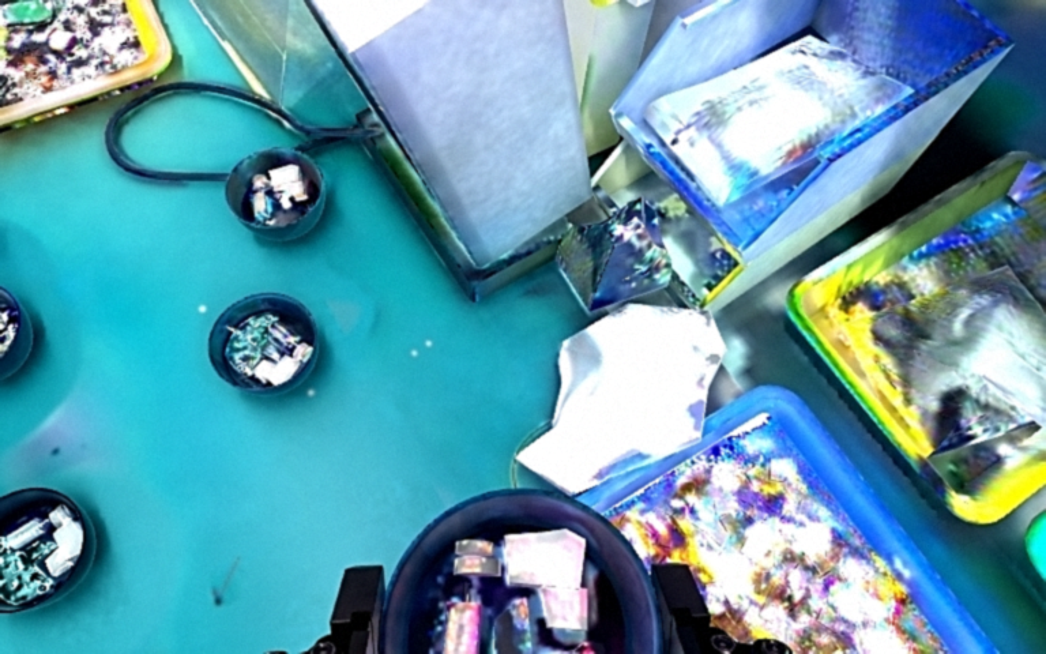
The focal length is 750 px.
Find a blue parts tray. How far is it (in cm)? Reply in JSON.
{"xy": [915, 571], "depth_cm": 40.7}
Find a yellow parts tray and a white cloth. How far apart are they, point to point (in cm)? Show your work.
Yellow parts tray: pixel (36, 105), depth ≈ 50.1 cm
White cloth: pixel (661, 383), depth ≈ 43.2 cm
Gap in the image plane ≈ 44.2 cm
Depth gap = 50.1 - 43.2 = 6.9 cm
Distance = √(gap in the image plane² + depth gap²) = √(44.2² + 6.9²) = 44.7 cm
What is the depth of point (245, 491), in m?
0.432
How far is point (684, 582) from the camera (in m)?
0.166
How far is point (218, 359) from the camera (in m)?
0.440
